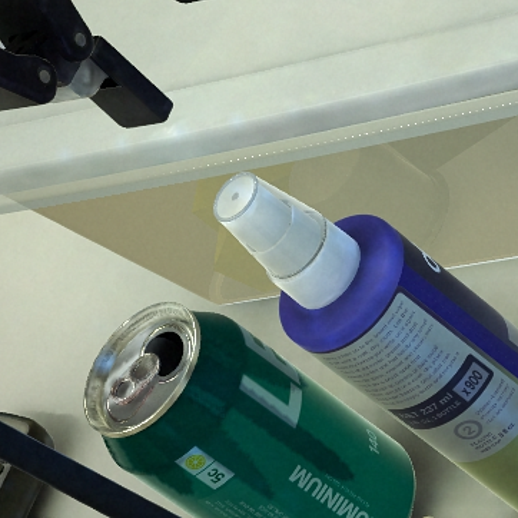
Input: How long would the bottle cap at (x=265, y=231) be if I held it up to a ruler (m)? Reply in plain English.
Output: The span of the bottle cap at (x=265, y=231) along its longest direction is 0.04 metres.
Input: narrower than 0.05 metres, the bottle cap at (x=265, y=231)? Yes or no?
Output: yes
